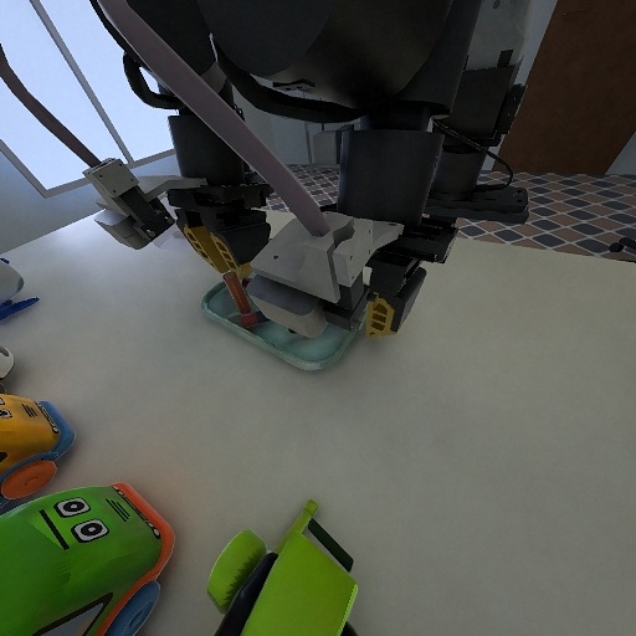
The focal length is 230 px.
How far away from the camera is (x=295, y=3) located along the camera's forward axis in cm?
5.2

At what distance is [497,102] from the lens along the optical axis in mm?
248

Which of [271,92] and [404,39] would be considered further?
[271,92]

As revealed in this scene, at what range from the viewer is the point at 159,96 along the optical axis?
0.145 metres

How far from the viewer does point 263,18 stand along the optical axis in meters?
0.057

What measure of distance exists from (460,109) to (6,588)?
475 millimetres

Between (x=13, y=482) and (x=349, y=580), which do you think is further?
(x=13, y=482)

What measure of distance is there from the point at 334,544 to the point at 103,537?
104 millimetres

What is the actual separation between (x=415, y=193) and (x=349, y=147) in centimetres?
4.4

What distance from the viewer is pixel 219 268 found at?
278 millimetres

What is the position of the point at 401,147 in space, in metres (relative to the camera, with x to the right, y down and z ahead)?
(0.041, -0.084, 0.113)

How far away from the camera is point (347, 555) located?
0.265 feet

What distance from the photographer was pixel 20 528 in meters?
0.094

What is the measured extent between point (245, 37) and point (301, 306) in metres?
0.083

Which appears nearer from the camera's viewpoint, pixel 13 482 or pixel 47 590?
pixel 47 590

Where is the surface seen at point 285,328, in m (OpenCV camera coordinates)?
(-0.033, 0.011, 0.231)

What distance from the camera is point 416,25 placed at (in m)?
0.068
